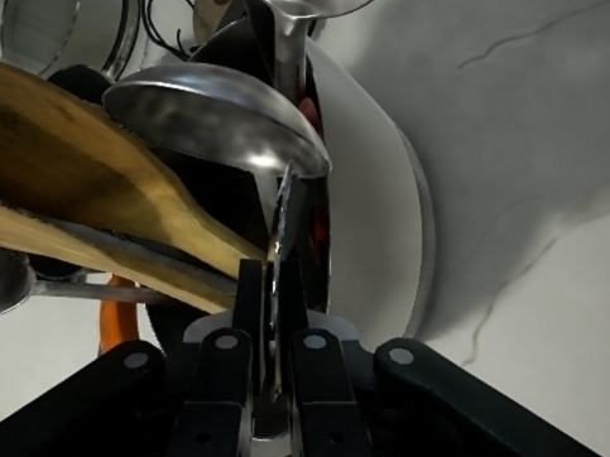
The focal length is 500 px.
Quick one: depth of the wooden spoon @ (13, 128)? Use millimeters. I'd say 144 millimeters.
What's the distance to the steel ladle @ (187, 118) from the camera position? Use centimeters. Looks like 16.5 centimeters.
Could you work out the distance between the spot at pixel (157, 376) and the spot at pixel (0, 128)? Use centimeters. Around 9.3 centimeters.
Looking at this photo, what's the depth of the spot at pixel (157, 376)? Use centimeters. Approximately 10.5 centimeters.
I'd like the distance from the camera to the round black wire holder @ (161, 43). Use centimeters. Approximately 37.5 centimeters.
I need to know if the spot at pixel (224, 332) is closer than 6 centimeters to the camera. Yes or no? no
